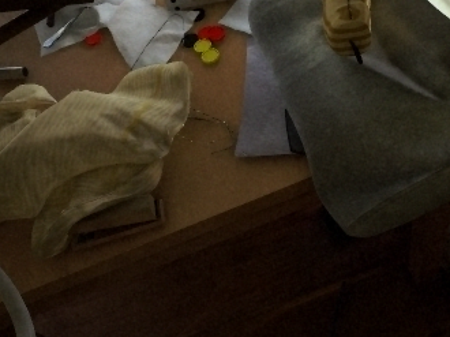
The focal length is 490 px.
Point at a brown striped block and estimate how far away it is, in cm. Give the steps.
Position in the image: (337, 12)
Opposite edges: (323, 15), (369, 15)
Apparent span = 369 - 323 = 46 px
True span: about 6.1 cm
Depth = focal length * true span / apparent span = 490 * 6.1 / 46 = 65.0 cm
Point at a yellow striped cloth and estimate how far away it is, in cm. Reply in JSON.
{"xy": [62, 160], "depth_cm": 68.7}
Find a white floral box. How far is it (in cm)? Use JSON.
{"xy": [177, 3], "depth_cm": 95.1}
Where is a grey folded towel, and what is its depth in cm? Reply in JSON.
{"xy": [424, 74], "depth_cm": 66.3}
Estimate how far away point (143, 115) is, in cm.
73.3
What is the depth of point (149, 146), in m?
0.716
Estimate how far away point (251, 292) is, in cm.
138.6
